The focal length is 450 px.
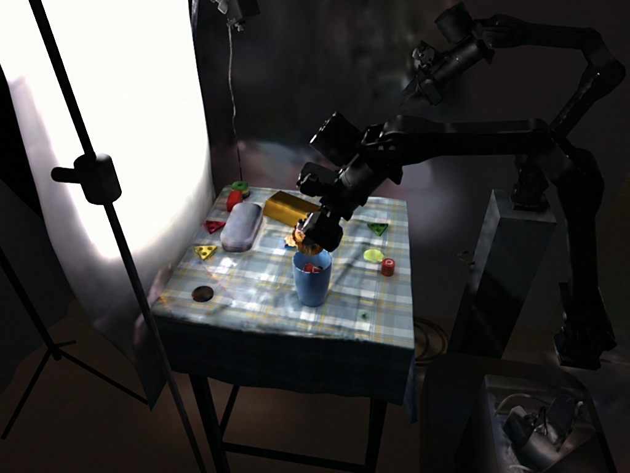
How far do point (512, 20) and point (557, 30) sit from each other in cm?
9.5

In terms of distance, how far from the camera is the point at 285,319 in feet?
2.907

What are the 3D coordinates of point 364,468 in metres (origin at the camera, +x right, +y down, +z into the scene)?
(0.133, 0.621, 1.203)

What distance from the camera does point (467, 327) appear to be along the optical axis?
143.3cm

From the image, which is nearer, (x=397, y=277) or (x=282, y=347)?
(x=282, y=347)

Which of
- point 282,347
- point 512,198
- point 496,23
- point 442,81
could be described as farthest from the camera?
point 512,198

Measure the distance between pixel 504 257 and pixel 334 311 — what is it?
0.602m

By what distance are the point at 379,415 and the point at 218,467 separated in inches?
23.85

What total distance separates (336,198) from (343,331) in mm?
277

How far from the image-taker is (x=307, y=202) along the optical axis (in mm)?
1132

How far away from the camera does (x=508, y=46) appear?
958 millimetres

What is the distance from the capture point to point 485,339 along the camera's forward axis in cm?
145.2

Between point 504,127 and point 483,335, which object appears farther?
point 483,335

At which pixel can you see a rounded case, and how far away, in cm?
(247,219), 108.7 cm

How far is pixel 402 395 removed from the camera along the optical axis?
2.983 feet

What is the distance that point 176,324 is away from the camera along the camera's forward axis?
89.9 cm

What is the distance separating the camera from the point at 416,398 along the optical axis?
90.3cm

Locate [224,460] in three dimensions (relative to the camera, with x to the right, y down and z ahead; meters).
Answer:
(-0.269, 0.669, 1.338)
